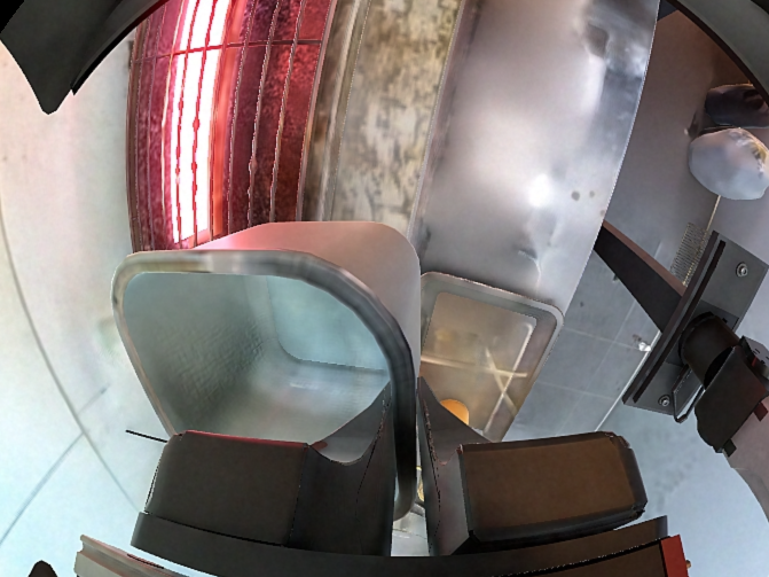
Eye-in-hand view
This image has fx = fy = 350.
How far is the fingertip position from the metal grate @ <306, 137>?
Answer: I estimate 17.7 centimetres.
